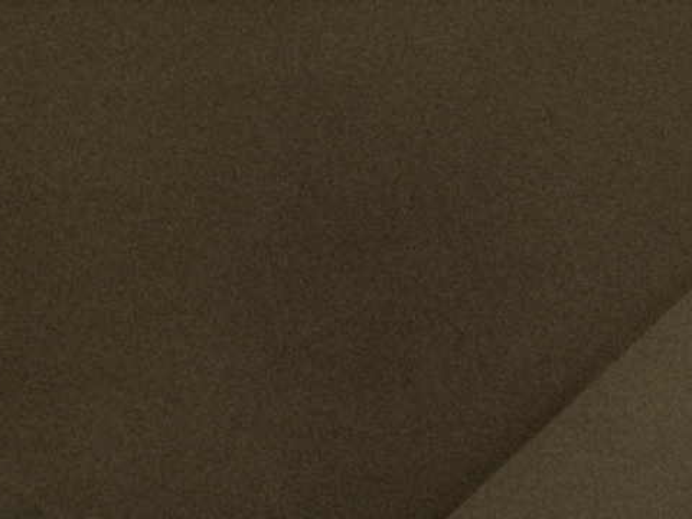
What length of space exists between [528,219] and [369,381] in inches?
1.00

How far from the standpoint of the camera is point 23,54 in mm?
112

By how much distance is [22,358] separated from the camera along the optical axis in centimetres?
11.9

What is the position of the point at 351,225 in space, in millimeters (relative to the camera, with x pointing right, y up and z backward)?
(1, 4, -117)

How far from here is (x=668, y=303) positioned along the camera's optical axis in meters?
0.122

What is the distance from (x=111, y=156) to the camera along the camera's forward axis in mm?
114

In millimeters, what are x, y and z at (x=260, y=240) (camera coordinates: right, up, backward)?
(-9, 2, -117)

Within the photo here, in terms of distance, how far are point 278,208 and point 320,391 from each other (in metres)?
0.022

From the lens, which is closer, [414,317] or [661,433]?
[414,317]

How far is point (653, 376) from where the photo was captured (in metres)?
0.222

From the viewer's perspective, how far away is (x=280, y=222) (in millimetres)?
117

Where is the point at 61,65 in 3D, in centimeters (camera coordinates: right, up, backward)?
(-3.0, 2.0, -11.2)

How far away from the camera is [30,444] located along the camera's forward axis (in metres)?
0.121

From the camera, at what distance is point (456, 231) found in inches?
4.63

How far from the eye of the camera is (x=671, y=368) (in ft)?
0.728

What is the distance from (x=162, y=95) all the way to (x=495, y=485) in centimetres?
14.0

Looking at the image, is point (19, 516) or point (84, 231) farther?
point (19, 516)

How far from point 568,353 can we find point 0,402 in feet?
0.211

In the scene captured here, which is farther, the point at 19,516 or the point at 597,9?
the point at 19,516
